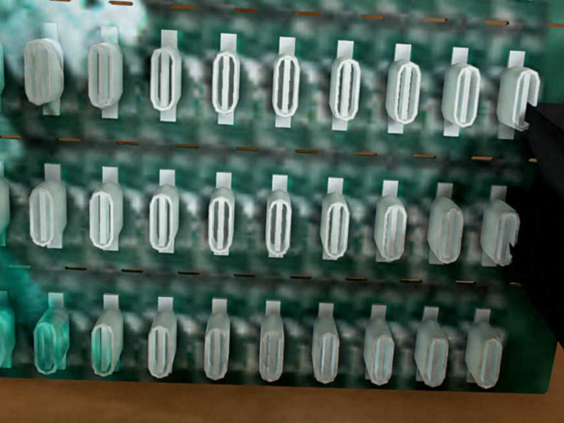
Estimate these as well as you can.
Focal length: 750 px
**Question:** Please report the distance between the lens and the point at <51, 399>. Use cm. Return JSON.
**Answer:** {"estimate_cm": 11.6}

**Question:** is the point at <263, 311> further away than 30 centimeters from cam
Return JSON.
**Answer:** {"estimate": false}

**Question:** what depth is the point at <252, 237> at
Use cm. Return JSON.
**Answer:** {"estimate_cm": 10.3}

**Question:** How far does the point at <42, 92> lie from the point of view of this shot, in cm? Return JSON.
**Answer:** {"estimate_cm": 9.2}

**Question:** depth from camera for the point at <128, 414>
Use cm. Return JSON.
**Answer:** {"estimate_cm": 11.1}

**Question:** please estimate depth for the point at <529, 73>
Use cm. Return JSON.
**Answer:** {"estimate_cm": 9.3}

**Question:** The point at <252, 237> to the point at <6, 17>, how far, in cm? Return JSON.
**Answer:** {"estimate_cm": 4.2}

